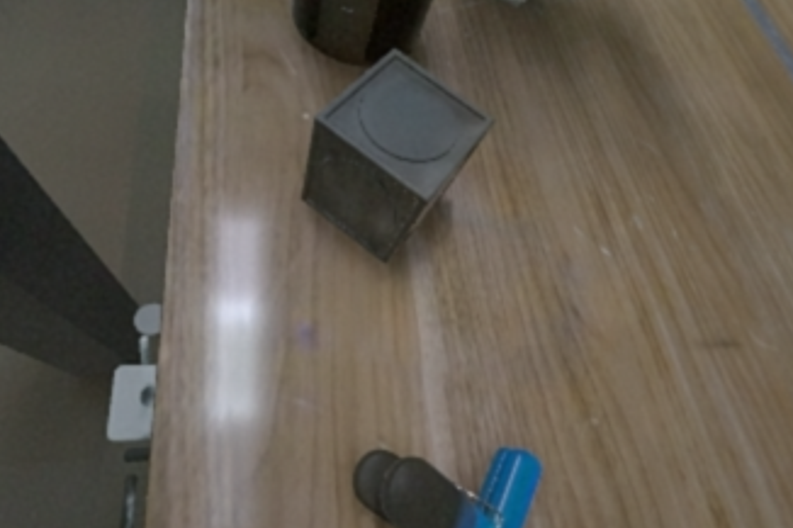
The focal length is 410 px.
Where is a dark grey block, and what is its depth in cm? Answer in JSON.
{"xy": [356, 178], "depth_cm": 16.3}
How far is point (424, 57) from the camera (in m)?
0.256
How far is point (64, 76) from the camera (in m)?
1.232
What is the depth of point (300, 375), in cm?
16.9
